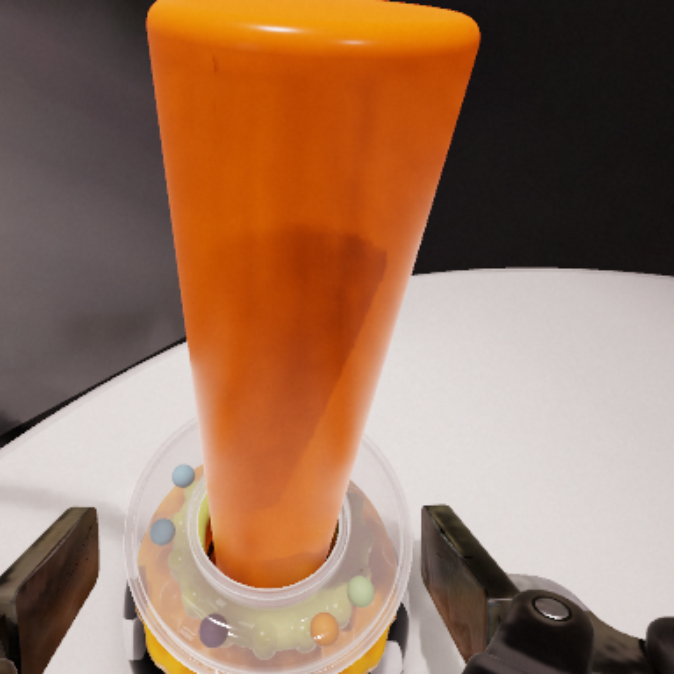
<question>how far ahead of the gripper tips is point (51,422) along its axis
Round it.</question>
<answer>The approach depth from the fingertips to point (51,422) is about 11 centimeters.</answer>
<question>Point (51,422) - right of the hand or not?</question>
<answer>No</answer>
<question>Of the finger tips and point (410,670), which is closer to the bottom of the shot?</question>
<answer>Point (410,670) is closer to the bottom edge than the finger tips.</answer>
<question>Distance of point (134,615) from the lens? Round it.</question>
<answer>Point (134,615) appears at a camera distance of 15 centimeters.</answer>
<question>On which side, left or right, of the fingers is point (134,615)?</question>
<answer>Horizontally, point (134,615) is offset from the gripper to the left.</answer>
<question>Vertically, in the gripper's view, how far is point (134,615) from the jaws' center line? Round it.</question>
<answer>Viewed through the wrist-mounted camera, point (134,615) is displaced vertically from the gripper's boresight by 4 centimeters down.</answer>
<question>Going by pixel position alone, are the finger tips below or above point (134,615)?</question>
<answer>The finger tips appear above point (134,615) in the frame.</answer>
